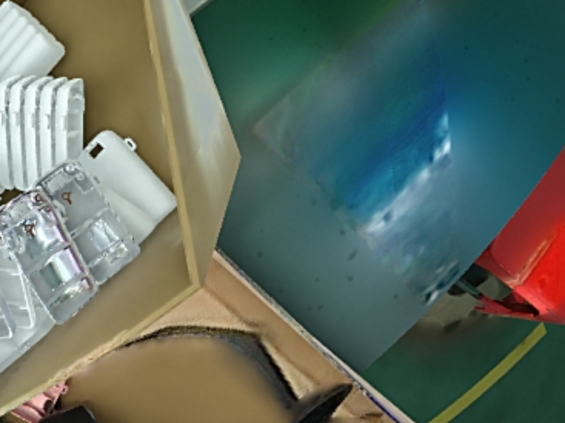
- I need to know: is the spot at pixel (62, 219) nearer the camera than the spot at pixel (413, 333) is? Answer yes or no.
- Yes
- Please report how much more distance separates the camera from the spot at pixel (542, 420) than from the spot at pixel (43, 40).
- 1065 mm
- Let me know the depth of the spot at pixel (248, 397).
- 398 mm
